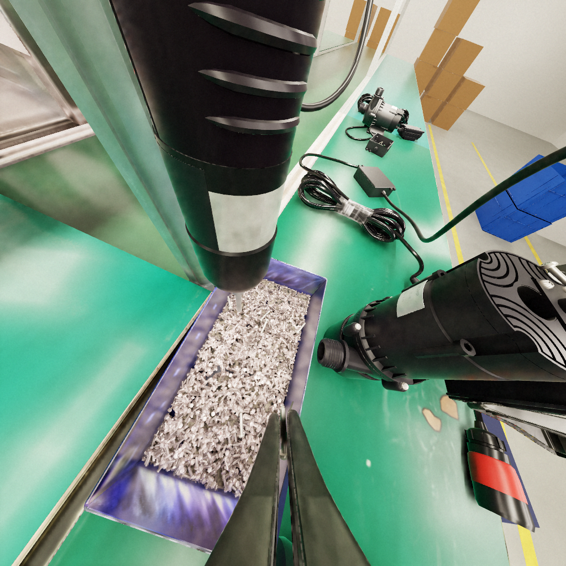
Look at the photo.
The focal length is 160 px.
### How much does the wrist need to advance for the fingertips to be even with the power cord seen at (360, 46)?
Looks like 16.0 cm.

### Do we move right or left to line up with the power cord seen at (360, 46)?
Looks like right.

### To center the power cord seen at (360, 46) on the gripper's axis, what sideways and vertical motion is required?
Shift 8.2 cm to the right and 28.9 cm up.

